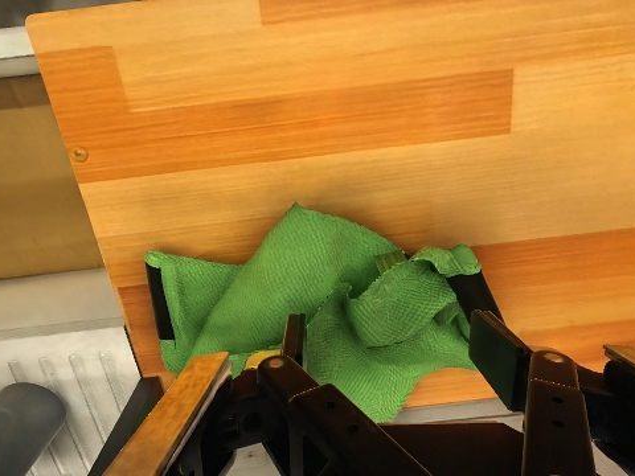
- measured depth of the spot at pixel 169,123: 18.9 cm
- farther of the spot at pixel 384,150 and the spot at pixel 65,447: the spot at pixel 65,447
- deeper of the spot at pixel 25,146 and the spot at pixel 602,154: the spot at pixel 25,146
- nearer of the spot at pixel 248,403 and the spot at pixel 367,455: the spot at pixel 367,455
